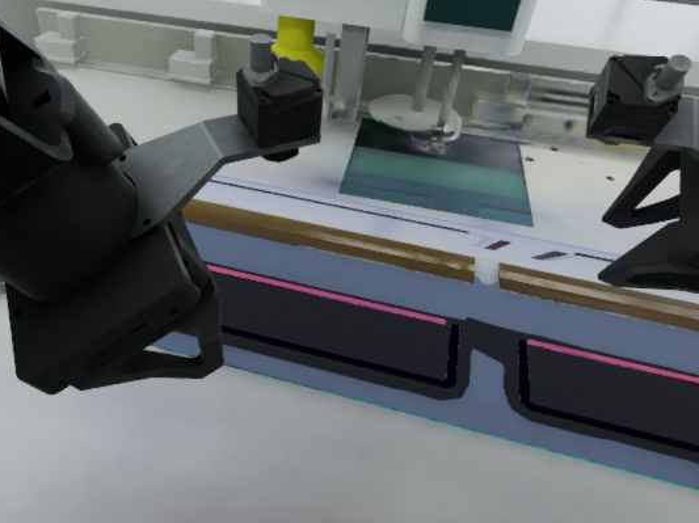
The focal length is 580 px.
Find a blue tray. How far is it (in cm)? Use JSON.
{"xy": [332, 299], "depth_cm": 46.2}
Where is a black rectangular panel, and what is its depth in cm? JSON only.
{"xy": [668, 442], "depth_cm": 37.2}
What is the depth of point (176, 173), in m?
0.210
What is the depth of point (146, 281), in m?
0.191
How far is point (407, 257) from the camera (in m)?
0.511
